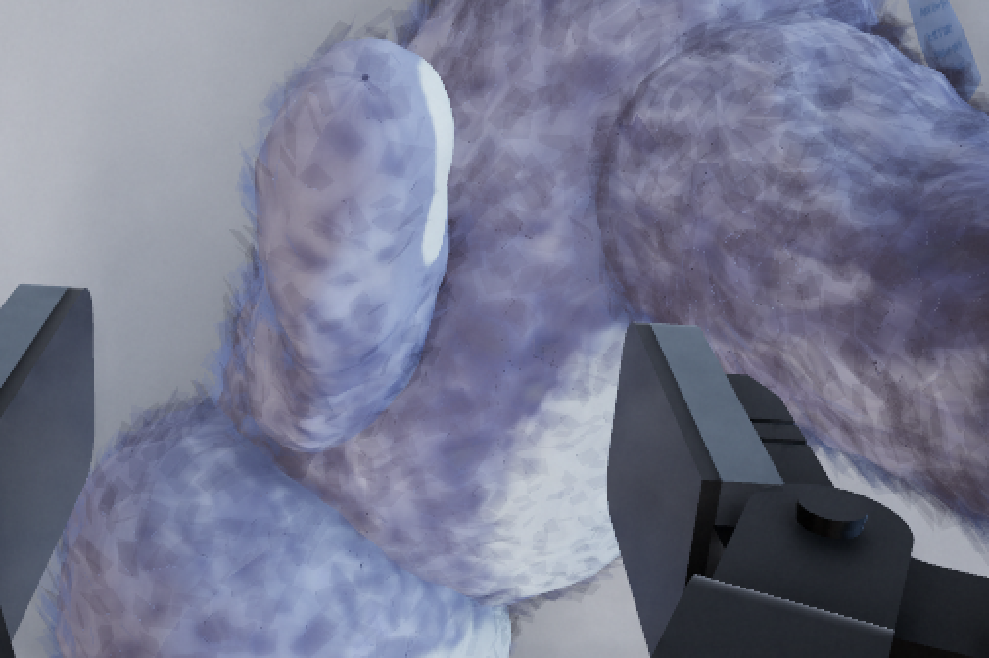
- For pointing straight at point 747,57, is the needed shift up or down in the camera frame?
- up
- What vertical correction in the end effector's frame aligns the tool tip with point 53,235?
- down 1.9 inches
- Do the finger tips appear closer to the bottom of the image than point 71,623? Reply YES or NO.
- NO
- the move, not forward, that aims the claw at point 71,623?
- left 2.3 inches, down 3.6 inches
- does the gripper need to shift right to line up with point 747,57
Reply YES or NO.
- YES
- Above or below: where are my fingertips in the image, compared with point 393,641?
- above
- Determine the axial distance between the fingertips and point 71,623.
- roughly 3.7 inches
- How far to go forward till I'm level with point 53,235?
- roughly 7.8 inches
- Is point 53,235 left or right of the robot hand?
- left
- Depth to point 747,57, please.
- roughly 8.6 inches
